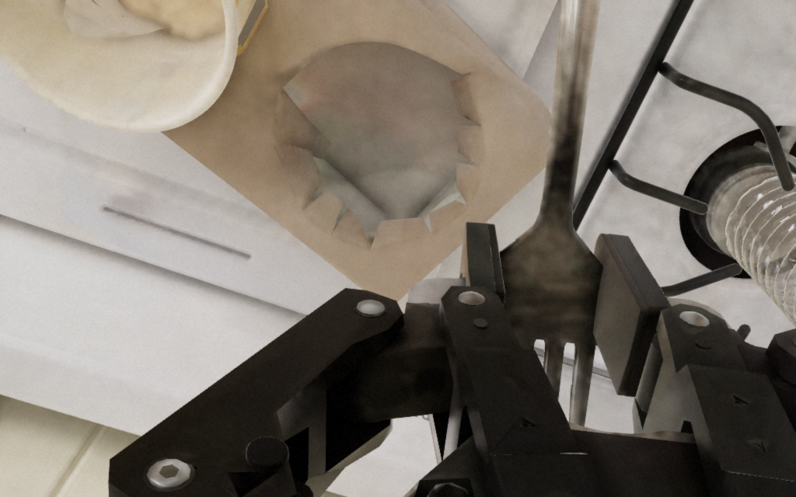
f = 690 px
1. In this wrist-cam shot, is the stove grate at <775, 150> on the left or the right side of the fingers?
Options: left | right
right
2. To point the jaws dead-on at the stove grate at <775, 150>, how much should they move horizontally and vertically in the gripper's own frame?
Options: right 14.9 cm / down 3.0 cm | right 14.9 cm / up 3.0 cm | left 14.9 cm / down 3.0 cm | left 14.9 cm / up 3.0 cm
right 14.9 cm / down 3.0 cm
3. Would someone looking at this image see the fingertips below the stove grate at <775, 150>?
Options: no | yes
yes
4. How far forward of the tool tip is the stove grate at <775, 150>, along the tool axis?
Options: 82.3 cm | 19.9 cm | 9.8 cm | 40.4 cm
19.9 cm
